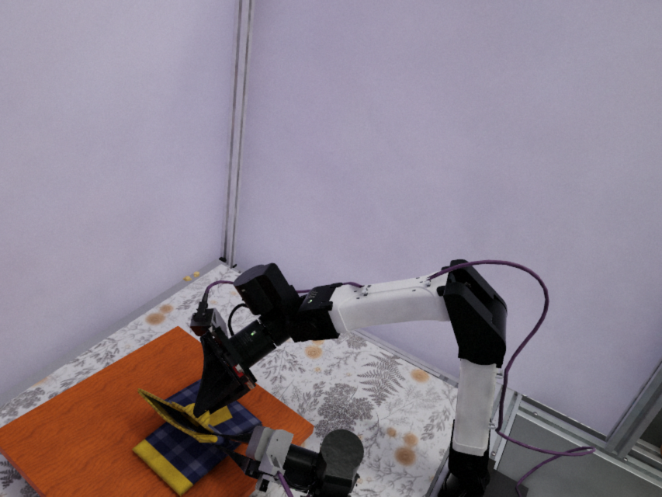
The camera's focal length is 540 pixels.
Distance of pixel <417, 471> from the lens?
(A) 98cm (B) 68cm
A
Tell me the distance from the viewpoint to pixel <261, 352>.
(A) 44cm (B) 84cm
B
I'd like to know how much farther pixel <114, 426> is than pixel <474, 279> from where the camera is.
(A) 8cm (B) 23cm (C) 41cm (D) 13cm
D
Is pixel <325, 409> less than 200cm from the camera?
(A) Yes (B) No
A
